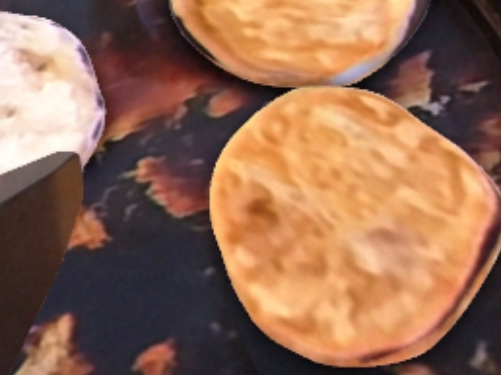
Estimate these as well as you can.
**Question:** Is the golden pancake seen at (379, 234) within a radius of 20 cm around the gripper fingertips? (Y/N)
**Answer:** N

**Question:** Is pixel (230, 78) within a radius of 23 cm around the gripper fingertips? (Y/N)
**Answer:** N

**Question:** Is pixel (480, 45) within a radius of 60 cm around the gripper fingertips? (Y/N)
**Answer:** Y

